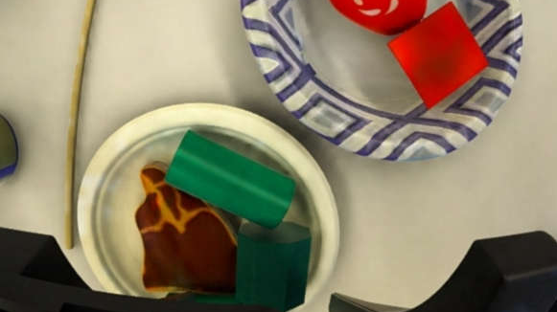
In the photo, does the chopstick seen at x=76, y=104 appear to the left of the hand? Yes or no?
Yes
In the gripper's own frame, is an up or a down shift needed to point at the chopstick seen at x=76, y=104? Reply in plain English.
For pointing at the chopstick seen at x=76, y=104, the required vertical shift in the end effector's frame is up.
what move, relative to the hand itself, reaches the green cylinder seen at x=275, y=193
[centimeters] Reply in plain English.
In gripper coordinates, the offset from the fingertips to the green cylinder seen at x=275, y=193 is 0.5 cm to the right, 4.0 cm up and 3.2 cm forward.
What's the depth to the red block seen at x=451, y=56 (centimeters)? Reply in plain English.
Seen from the camera, the red block seen at x=451, y=56 lies at a depth of 14.1 cm.
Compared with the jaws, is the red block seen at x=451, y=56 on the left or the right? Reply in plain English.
Horizontally, the red block seen at x=451, y=56 is offset from the gripper to the right.
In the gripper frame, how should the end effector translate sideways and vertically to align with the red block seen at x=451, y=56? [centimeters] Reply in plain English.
Aligning the claw with the red block seen at x=451, y=56 in the gripper's frame takes 8.7 cm to the right and 10.8 cm up.
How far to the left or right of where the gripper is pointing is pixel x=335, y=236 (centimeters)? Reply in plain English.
The left/right gap between the gripper fingers and pixel x=335, y=236 measures 3.9 cm to the right.
